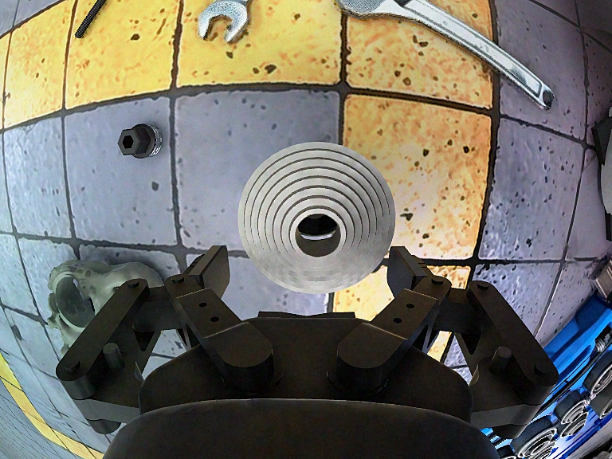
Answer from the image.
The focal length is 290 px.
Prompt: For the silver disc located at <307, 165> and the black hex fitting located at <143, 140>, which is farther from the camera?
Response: the black hex fitting

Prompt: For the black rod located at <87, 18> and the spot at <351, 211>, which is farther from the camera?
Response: the black rod located at <87, 18>

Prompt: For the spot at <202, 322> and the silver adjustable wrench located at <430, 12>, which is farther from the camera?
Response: the silver adjustable wrench located at <430, 12>

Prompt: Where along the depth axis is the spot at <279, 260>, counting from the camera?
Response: 12.9 centimetres

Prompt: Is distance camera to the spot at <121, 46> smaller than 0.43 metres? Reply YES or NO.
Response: YES

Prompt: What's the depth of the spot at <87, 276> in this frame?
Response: 22.9 centimetres

